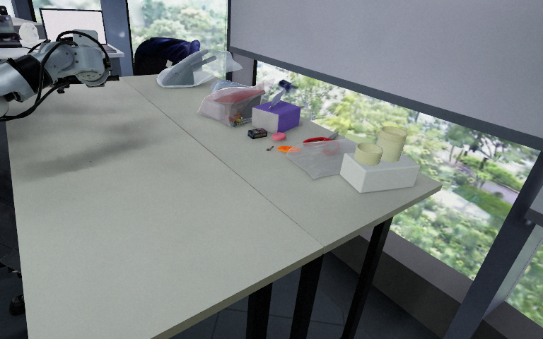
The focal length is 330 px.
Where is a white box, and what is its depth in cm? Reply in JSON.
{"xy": [375, 180], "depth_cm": 70.6}
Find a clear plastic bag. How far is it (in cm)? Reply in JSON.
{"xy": [219, 61], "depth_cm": 136.4}
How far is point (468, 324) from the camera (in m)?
1.154
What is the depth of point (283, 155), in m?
0.846
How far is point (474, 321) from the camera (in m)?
1.135
